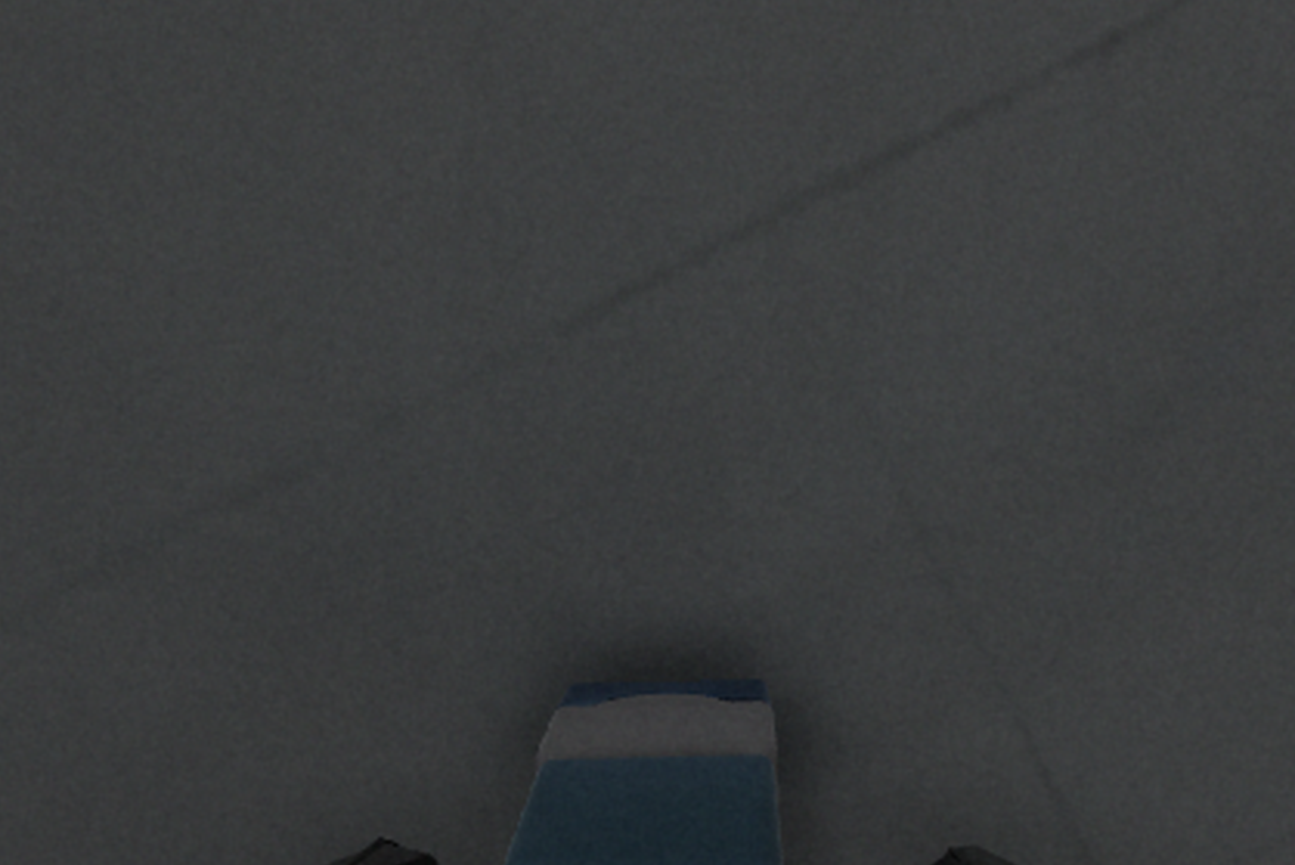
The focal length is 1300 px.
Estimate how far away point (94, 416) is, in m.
0.14
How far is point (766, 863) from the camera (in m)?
0.10
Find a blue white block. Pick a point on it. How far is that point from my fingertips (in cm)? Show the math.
Where the fingertips would meet: pixel (672, 836), depth ≈ 11.5 cm
Blue white block: pixel (726, 686), depth ≈ 14.4 cm
Ahead = object depth - fingertip depth = 14.4 - 11.5 = 2.9 cm
Right of the fingertips ≈ 0.4 cm
Down from the fingertips ≈ -0.9 cm
Total distance = sqrt(ahead^2 + right^2 + down^2) = sqrt(2.9^2 + 0.4^2 + (-0.9)^2) = 3.1 cm
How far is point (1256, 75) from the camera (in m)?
0.14
